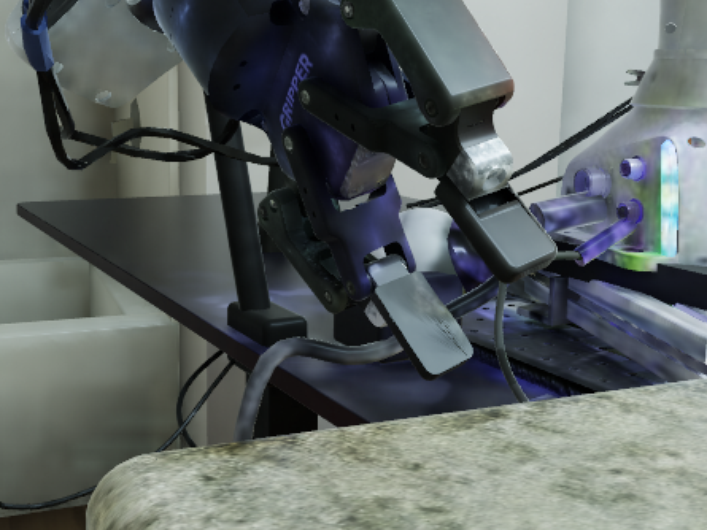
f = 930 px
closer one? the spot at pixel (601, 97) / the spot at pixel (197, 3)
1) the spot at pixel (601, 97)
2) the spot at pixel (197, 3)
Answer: 2
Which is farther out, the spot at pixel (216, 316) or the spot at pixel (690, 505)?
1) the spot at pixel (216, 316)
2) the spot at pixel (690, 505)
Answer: 1
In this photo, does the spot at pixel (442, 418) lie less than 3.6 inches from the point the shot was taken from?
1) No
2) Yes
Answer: 1
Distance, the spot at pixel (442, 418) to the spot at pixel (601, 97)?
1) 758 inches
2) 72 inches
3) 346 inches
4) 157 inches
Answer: 2
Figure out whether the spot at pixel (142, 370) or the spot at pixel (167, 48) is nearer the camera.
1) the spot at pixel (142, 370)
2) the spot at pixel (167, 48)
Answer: 2
